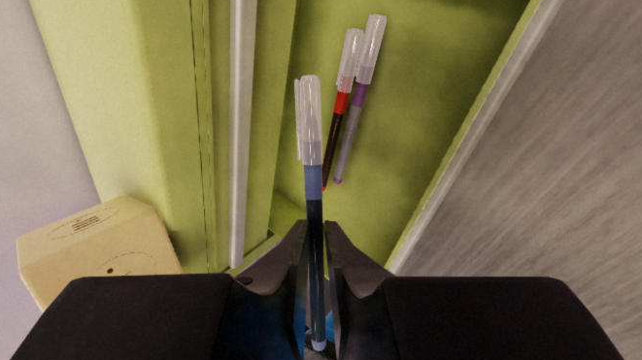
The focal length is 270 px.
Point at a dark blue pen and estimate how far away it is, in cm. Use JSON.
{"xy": [319, 327], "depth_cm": 14.6}
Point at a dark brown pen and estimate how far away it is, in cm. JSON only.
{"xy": [342, 95], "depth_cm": 20.7}
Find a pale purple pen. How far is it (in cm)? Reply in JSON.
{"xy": [352, 126], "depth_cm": 21.2}
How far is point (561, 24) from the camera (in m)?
0.15
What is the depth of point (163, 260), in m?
0.15
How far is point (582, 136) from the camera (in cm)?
16.3
